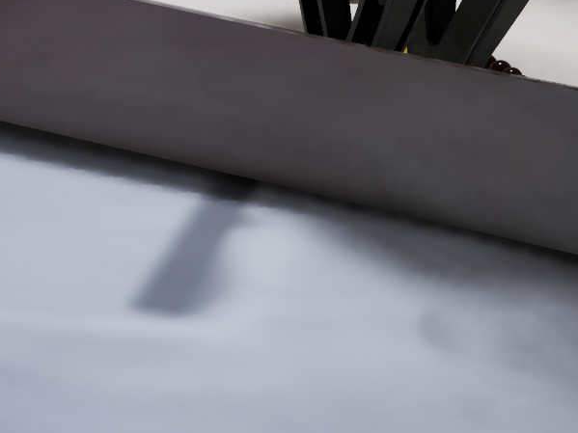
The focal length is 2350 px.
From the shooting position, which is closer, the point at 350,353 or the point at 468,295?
the point at 350,353

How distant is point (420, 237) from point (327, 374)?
6.6cm

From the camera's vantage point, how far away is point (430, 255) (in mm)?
459

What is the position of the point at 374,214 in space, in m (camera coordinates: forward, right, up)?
(0.475, 0.017, 0.000)

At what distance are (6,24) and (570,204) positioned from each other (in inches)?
4.81

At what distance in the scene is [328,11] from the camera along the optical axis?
50.2 cm

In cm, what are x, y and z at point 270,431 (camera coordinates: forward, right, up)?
(38.7, -0.3, -3.5)

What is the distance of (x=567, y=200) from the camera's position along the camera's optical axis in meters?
0.462

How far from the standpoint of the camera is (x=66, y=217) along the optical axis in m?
0.460

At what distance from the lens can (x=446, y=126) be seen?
0.463 meters

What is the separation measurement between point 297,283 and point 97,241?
40mm

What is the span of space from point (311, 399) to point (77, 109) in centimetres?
11.5

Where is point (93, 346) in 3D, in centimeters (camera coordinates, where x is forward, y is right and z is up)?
(40.8, -3.4, -2.3)

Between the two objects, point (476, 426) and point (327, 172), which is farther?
point (327, 172)

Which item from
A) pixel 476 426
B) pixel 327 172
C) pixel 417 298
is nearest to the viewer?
pixel 476 426

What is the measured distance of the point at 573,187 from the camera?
1.512ft

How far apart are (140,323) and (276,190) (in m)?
0.071

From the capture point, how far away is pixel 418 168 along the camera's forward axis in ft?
1.539

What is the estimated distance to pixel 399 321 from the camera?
430mm

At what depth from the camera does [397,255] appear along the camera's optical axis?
1.500 feet

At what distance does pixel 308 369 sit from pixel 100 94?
10.1 centimetres

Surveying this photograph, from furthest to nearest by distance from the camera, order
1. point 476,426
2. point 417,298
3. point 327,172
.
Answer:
point 327,172
point 417,298
point 476,426
